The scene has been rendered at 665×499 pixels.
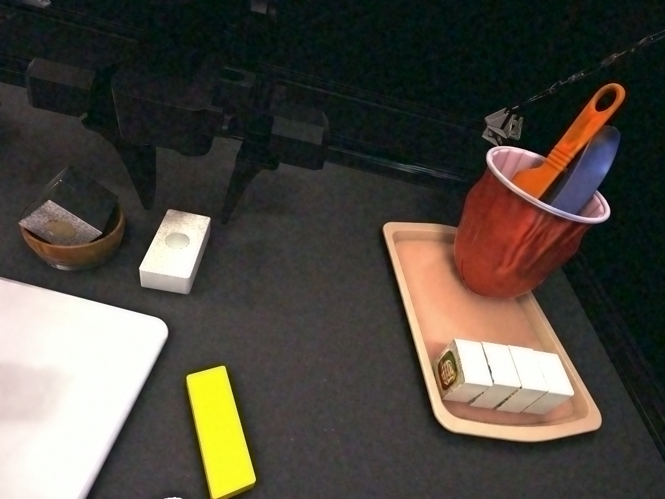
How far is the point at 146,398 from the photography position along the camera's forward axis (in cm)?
25.5

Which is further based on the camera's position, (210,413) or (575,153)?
(575,153)

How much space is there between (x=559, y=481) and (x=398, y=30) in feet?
1.87

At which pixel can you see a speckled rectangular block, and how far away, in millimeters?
(186, 249), 319 millimeters

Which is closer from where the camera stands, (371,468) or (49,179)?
(371,468)

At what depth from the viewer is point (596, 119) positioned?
0.33m

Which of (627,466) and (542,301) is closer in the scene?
(627,466)

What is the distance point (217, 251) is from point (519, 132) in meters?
0.53

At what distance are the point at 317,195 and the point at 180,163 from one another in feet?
0.48

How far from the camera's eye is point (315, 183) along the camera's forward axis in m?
0.46

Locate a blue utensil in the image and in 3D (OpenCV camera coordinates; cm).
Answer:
(604, 143), at (22.2, -8.6, 33.3)

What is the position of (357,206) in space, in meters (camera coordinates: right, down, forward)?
(0.028, -0.048, 0.453)

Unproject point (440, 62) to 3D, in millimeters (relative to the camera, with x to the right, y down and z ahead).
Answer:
(163, -283, 615)

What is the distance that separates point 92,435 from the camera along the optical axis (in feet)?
0.75

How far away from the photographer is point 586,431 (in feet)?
1.00

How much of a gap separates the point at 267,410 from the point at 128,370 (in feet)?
0.30

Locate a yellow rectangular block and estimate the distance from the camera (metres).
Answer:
(223, 444), 0.238 metres

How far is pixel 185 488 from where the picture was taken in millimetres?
227

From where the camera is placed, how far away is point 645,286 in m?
0.39

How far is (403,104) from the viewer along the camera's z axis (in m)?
0.64
